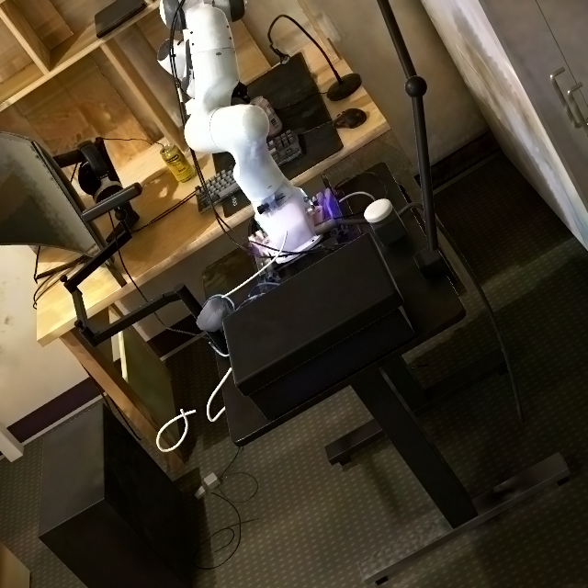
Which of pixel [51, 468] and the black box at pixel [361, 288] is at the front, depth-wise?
the black box at pixel [361, 288]
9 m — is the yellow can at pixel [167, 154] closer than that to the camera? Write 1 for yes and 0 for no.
1
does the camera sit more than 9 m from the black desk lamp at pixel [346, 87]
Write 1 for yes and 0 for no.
0
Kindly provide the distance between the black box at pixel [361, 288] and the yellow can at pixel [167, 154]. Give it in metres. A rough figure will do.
approximately 1.3 m
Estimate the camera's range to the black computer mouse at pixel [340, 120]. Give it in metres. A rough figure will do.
approximately 3.5 m
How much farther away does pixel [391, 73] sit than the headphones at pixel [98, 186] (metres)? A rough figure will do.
approximately 0.6 m
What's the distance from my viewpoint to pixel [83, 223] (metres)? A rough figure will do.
approximately 3.3 m
